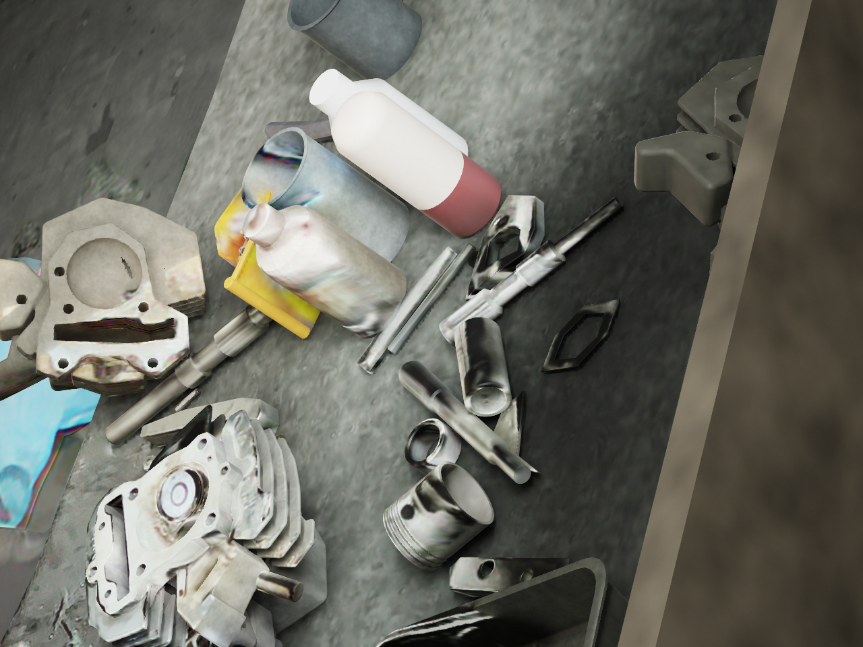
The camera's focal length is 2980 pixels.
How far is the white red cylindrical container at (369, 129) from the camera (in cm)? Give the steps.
True size ≈ 13.0 cm
Edges: (339, 107), (492, 217)
Size in pixels = √((492 - 339)² + (217 - 107)²) = 188 px
Depth = focal length × true size / size in pixels = 2980 × 13.0 / 188 = 206.1 cm
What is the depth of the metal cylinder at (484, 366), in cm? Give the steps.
True size ≈ 3.0 cm
Edges: (459, 370), (506, 363)
Size in pixels = √((506 - 459)² + (370 - 363)²) = 48 px
Depth = focal length × true size / size in pixels = 2980 × 3.0 / 48 = 186.2 cm
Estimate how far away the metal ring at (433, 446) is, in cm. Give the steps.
True size ≈ 3.4 cm
Edges: (418, 470), (447, 426)
Size in pixels = √((447 - 418)² + (470 - 426)²) = 53 px
Depth = focal length × true size / size in pixels = 2980 × 3.4 / 53 = 191.2 cm
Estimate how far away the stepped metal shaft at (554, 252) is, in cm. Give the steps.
True size ≈ 14.7 cm
Edges: (445, 338), (620, 200)
Size in pixels = √((620 - 445)² + (338 - 200)²) = 223 px
Depth = focal length × true size / size in pixels = 2980 × 14.7 / 223 = 196.4 cm
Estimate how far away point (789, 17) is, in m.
1.484
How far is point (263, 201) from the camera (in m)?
2.035
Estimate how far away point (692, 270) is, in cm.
181.1
